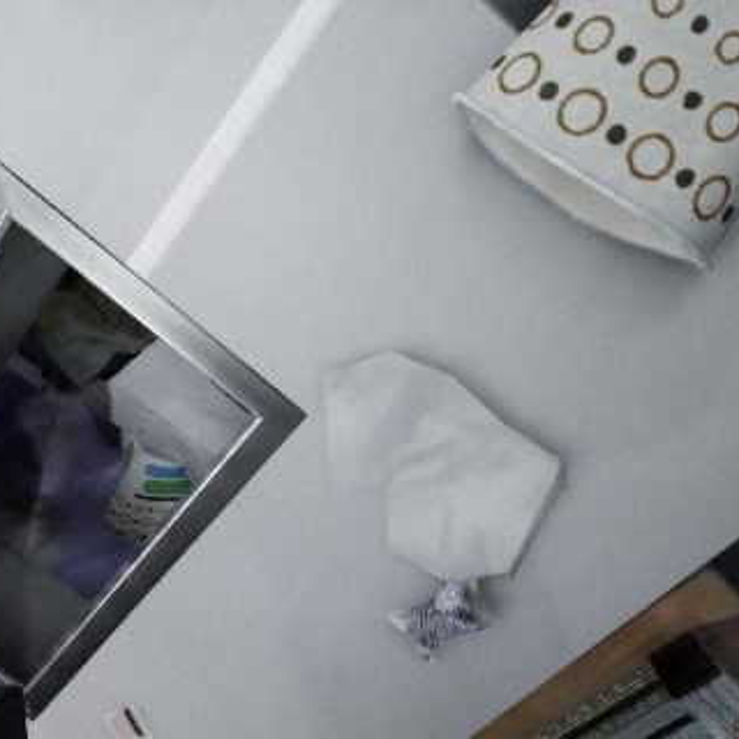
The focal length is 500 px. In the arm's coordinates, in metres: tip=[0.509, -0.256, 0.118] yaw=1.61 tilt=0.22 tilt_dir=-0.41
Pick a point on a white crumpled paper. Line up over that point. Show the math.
White crumpled paper: pixel (449, 469)
Spot straight below the gripper: (384, 365)
Offset right in the image ≈ 0.033 m
Offset up in the image ≈ -0.054 m
Image right, in the arm's axes = (cos(yaw), sin(yaw)) = (cos(1.61), sin(1.61)) = (-0.039, 0.999)
Image up, in the arm's axes = (-sin(yaw), cos(yaw)) = (-0.999, -0.039)
Move = offset right · image right + offset up · image up = 0.033 · (-0.039, 0.999) + (-0.054) · (-0.999, -0.039) = (0.053, 0.035) m
Target = tip + move = (0.509, -0.256) + (0.053, 0.035) = (0.562, -0.221) m
Distance to move = √(0.053² + 0.035²) = 0.064 m
Lined up before moving (within 0.02 m)? 0.064 ≥ 0.02, so no
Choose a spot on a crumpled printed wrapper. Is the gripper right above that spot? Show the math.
Crumpled printed wrapper: pixel (451, 617)
Spot straight below the gripper: (384, 365)
Offset right in the image ≈ 0.038 m
Offset up in the image ≈ -0.137 m
Image right, in the arm's axes = (cos(yaw), sin(yaw)) = (cos(1.61), sin(1.61)) = (-0.039, 0.999)
Image up, in the arm's axes = (-sin(yaw), cos(yaw)) = (-0.999, -0.039)
Move = offset right · image right + offset up · image up = 0.038 · (-0.039, 0.999) + (-0.137) · (-0.999, -0.039) = (0.135, 0.043) m
Target = tip + move = (0.509, -0.256) + (0.135, 0.043) = (0.644, -0.213) m
Distance to move = √(0.135² + 0.043²) = 0.142 m
Lined up (within 0.02 m)? 0.142 ≥ 0.02, so no
